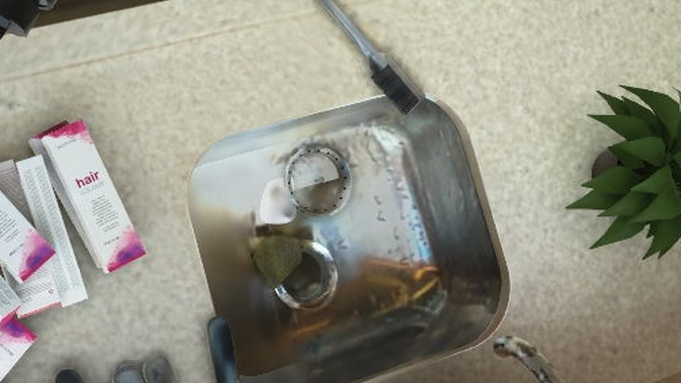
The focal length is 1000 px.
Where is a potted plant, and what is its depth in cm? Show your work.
Pixel: (680, 202)
Edges: (653, 254), (657, 92)
Apparent span = √((657 − 653)² + (254 − 92)²) = 162 px
Actual span ≈ 20.2 cm
Distance from the camera = focal length × actual span / apparent span = 1000 × 20.2 / 162 = 124.7 cm
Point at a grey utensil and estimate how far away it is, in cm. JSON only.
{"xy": [397, 94], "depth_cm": 126.0}
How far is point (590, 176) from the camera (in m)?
1.331
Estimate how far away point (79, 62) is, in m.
1.161
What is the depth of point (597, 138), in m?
1.344
